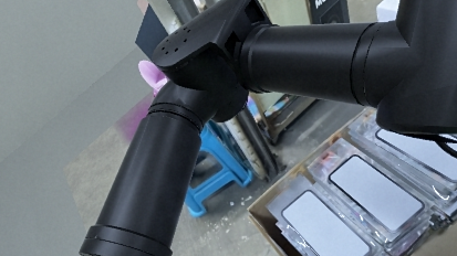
| the packaged phone case at (343, 167) actual length | 205 millimetres |
| the packaged phone case at (343, 167) grip opening | 99 millimetres |
| the white phone case packet at (352, 247) depth (from camera) | 548 millimetres |
| the packaged phone case at (343, 167) depth estimate | 641 millimetres |
